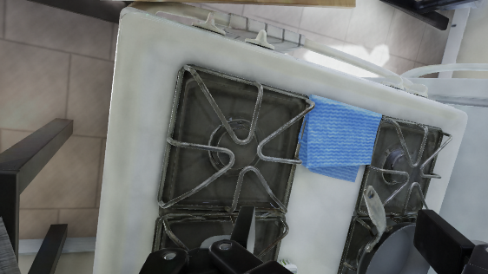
[request] 17 centimeters forward along the gripper axis — would that still leave it short of the blue towel at (339, 146)?
A) Yes
B) No
[reply] A
[request] 20 centimeters forward along the gripper axis — would that still leave it short of the burner grate at (251, 133)?
A) Yes
B) No
[reply] A
[request] 30 centimeters forward along the gripper axis — would that still leave it short of the surface at (124, 24)?
A) No
B) Yes
[reply] A
